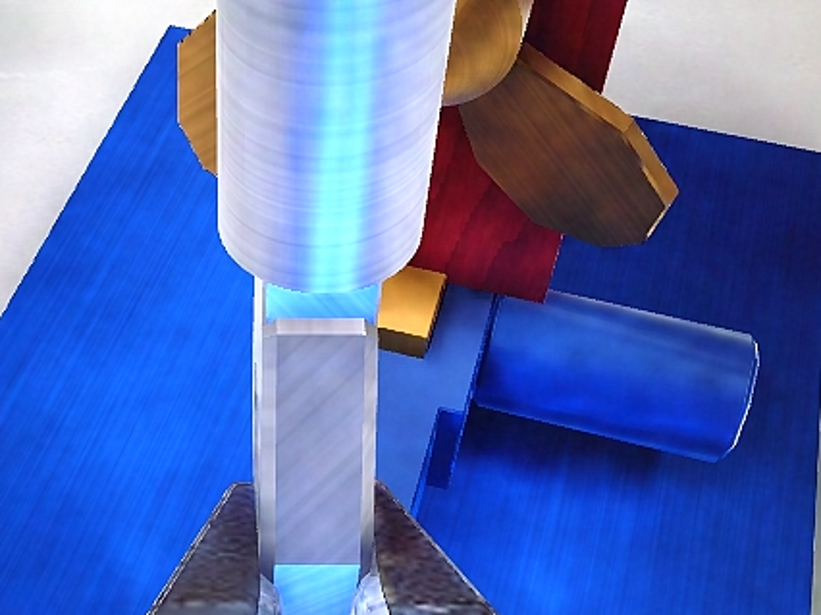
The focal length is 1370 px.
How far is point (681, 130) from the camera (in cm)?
24.6
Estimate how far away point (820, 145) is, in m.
0.26
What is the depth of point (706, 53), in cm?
27.9
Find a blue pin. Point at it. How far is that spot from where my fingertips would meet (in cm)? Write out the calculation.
Where the fingertips would meet: at (303, 531), depth: about 11.6 cm
Blue pin: at (600, 376), depth: about 17.5 cm
Ahead = object depth - fingertip depth = 17.5 - 11.6 = 5.9 cm
Right of the fingertips: about 4.1 cm
Down from the fingertips: about -1.7 cm
Distance = sqrt(ahead^2 + right^2 + down^2) = sqrt(5.9^2 + 4.1^2 + (-1.7)^2) = 7.4 cm
